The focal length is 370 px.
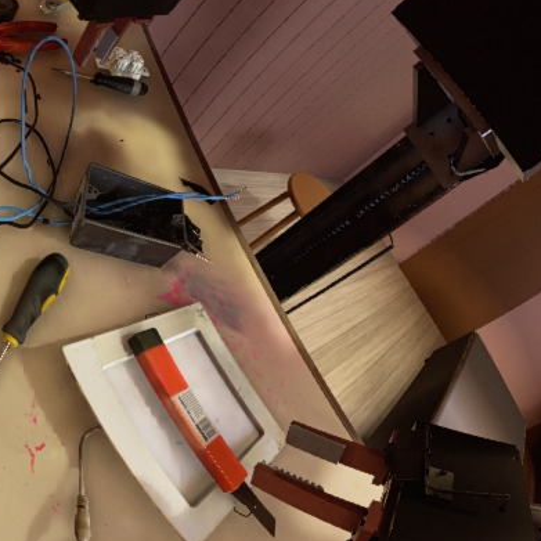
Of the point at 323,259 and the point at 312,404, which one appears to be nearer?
the point at 312,404

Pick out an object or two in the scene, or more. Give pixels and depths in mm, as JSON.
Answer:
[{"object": "red utility knife", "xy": [154, 364], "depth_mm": 269}]

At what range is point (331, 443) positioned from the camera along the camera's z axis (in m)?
0.24

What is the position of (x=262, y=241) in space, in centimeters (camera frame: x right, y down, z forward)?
(-3.4, -11.8, 151.7)

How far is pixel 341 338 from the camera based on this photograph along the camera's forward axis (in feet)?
6.27

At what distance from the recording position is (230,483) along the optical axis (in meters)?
0.26

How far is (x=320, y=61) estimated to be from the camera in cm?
141.2

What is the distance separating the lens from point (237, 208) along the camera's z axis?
1867 mm

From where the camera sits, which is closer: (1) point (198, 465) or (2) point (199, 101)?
(1) point (198, 465)

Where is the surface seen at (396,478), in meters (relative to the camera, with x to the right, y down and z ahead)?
(0.067, 0.123, 0.185)

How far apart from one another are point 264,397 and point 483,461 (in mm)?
227

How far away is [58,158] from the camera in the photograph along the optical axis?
335 millimetres

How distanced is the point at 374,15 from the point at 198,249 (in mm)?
1410

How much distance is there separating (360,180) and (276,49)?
82.4cm

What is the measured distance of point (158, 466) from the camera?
236mm

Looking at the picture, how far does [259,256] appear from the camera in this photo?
0.93 metres

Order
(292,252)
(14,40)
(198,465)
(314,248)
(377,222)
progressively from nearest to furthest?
1. (198,465)
2. (14,40)
3. (377,222)
4. (314,248)
5. (292,252)

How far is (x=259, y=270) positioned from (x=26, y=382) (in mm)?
314
